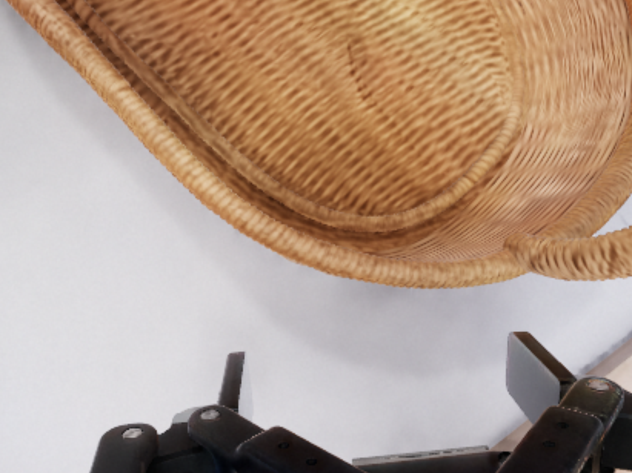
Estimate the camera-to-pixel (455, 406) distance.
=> 287 mm
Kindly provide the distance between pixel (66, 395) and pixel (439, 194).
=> 199 mm
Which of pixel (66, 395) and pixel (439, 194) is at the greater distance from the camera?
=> pixel (439, 194)
